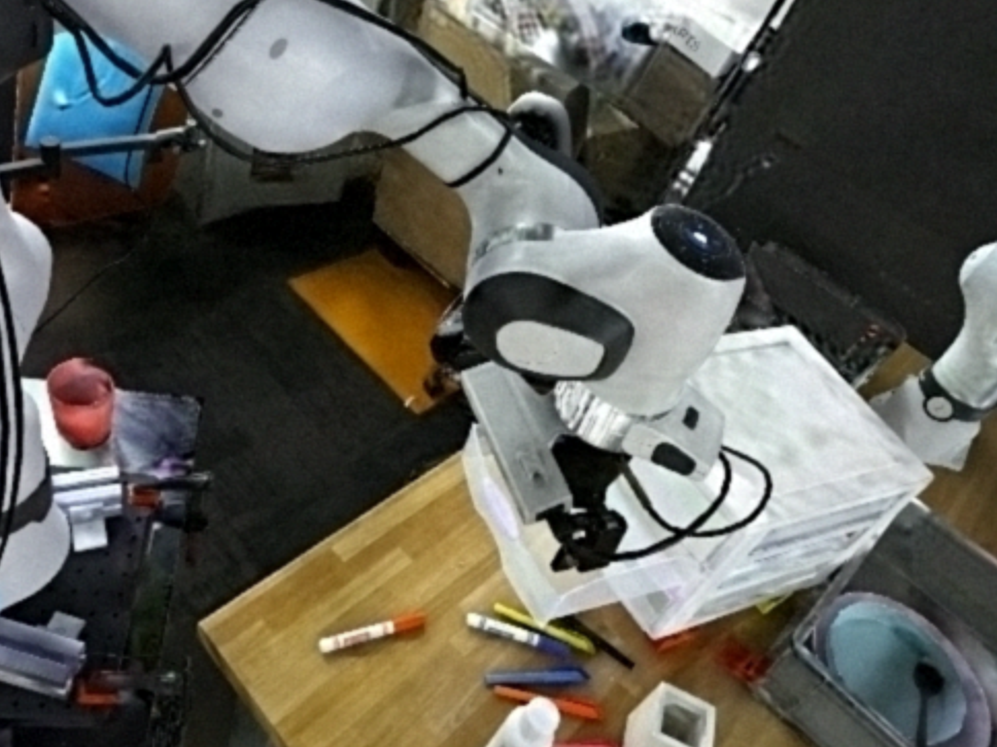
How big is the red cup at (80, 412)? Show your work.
Physical size: about 12.0 cm
Edge pixels: (80, 358), (80, 450)
Size in the image = 450 - 358 = 92 px
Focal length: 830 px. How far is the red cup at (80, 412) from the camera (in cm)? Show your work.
Depth = focal length * physical size / size in the image = 830 * 12.0 / 92 = 108.3 cm
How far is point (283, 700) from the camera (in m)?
0.94
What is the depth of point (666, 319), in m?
0.53
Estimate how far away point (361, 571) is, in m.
1.08
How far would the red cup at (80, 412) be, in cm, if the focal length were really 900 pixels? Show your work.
Depth = focal length * physical size / size in the image = 900 * 12.0 / 92 = 117.4 cm
